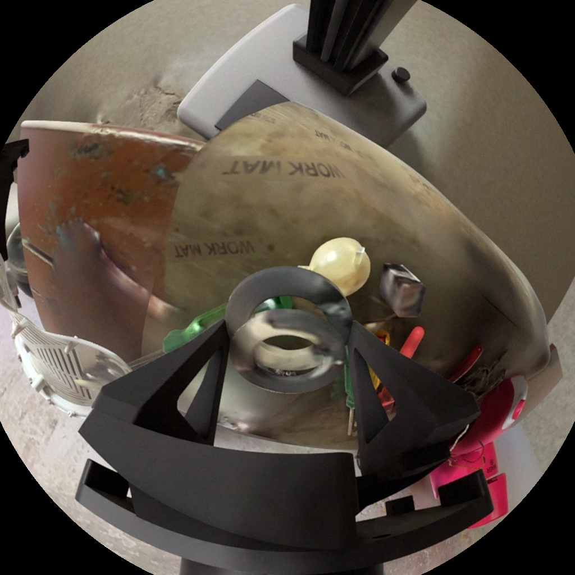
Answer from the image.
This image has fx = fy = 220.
Operator: What's the distance between pixel 376,328 and the red handled pliers near 469,364, in cm? Use a full sentence.
Robot: The red handled pliers near 469,364 lies at a distance from pixel 376,328 of about 16 cm.
Operator: Which is the far one, the red handled pliers near 469,364 or the small rectangular block near 405,293? Use a full sentence.
Robot: Given the red handled pliers near 469,364 and the small rectangular block near 405,293, the farther one from the lens is the red handled pliers.
Operator: Can you tell how far the grey flat ring near 246,352 is from the camera, in cm? Use a full sentence.
Robot: Measured from the camera, the grey flat ring near 246,352 is 12 cm away.
Operator: What's the range from the camera to pixel 210,285, in cm? Use a full sentence.
Robot: The camera is separated from pixel 210,285 by 17 cm.
Operator: nearer the camera? pixel 292,293 or pixel 201,205
Use a full sentence.
Robot: Comparing pixel 292,293 and pixel 201,205, the smaller distance from the camera belongs to pixel 292,293.
